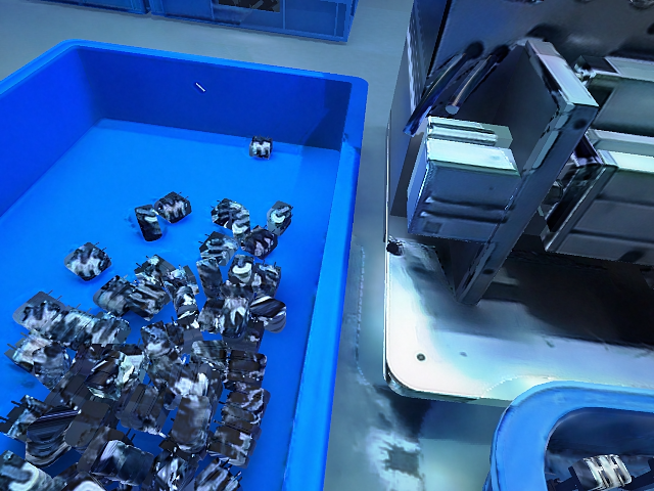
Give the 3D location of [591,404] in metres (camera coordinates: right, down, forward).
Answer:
(0.122, 0.074, 0.183)

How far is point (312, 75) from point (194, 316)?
0.246 metres

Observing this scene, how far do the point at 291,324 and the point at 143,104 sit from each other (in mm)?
292

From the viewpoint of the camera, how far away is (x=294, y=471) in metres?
0.147

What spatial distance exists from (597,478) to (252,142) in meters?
0.353

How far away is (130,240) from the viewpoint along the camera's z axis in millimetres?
310

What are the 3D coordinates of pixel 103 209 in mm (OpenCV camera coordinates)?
(-187, -30, 331)

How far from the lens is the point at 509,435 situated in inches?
6.71

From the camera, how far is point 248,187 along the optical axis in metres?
0.364

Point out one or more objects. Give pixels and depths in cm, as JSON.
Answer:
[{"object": "dark grey block", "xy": [93, 410], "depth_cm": 20.6}]

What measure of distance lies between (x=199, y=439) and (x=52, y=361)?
100 mm

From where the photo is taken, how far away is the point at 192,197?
0.349 meters

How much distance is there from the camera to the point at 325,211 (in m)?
0.351

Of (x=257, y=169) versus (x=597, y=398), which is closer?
(x=597, y=398)

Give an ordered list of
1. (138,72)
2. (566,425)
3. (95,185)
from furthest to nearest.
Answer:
1. (138,72)
2. (95,185)
3. (566,425)

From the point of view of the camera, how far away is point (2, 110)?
30.7 centimetres

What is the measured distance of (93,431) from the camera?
199mm

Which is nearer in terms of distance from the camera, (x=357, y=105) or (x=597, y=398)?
(x=597, y=398)
